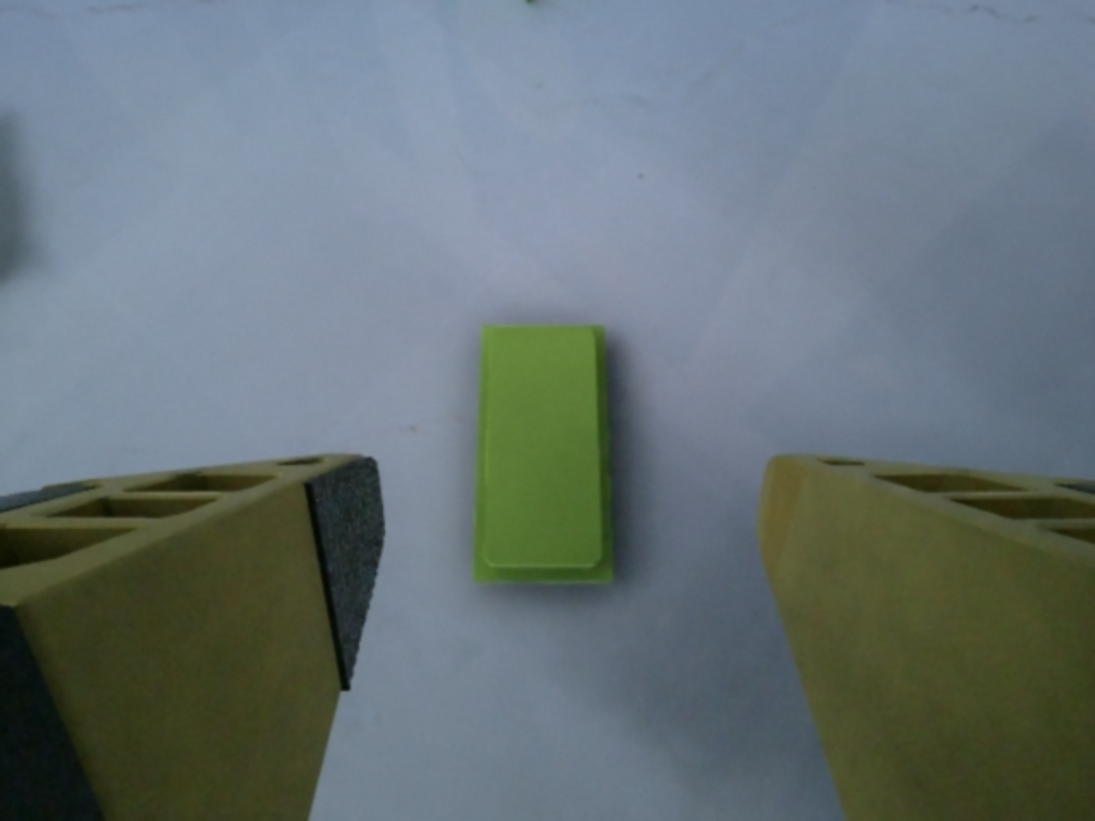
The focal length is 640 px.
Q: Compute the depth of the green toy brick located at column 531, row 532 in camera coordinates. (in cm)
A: 14.3
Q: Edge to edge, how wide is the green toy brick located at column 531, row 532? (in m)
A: 0.031
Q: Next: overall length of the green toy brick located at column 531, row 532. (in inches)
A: 2.4
